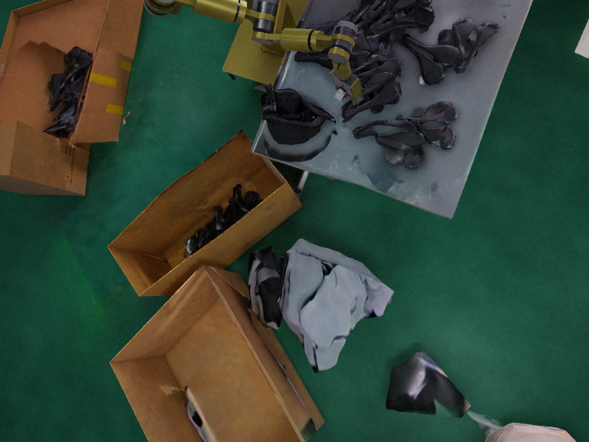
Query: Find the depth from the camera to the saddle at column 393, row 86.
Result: It's 1.94 m away.
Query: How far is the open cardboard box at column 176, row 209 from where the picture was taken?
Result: Estimated at 2.63 m.
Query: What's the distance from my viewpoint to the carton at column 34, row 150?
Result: The camera is 2.65 m from the carton at column 34, row 150.
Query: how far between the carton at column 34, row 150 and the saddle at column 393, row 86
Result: Best guess: 1.84 m.
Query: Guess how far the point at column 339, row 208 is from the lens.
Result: Close to 2.78 m.
